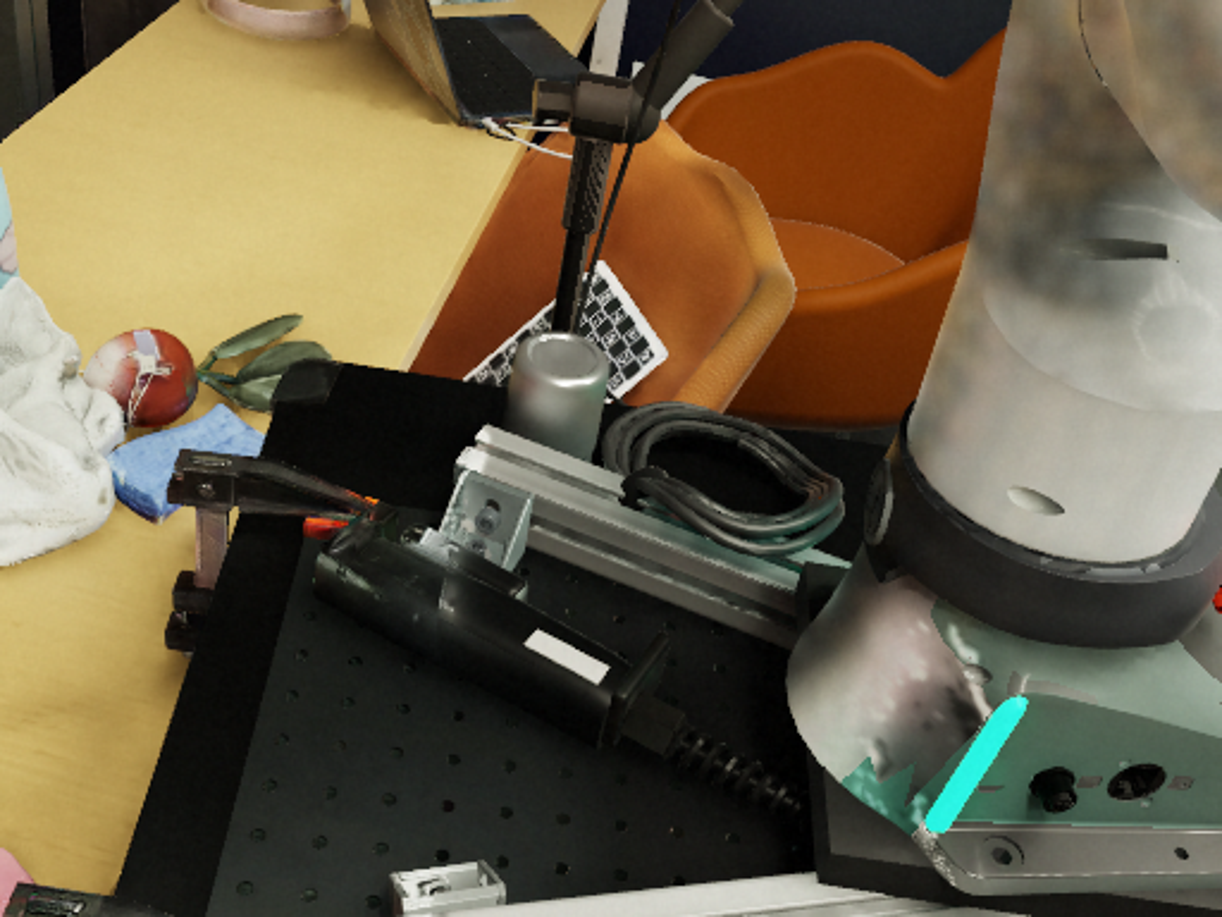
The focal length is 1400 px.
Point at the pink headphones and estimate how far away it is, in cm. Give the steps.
Position in the image: (263, 22)
Edge pixels: (217, 20), (350, 20)
Size in the image = 350 - 217 = 133 px
True size: about 15.3 cm
Depth = focal length * true size / size in the image = 1400 * 15.3 / 133 = 161.1 cm
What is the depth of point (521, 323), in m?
1.607
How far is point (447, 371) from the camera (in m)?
1.655
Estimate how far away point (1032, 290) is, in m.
0.461
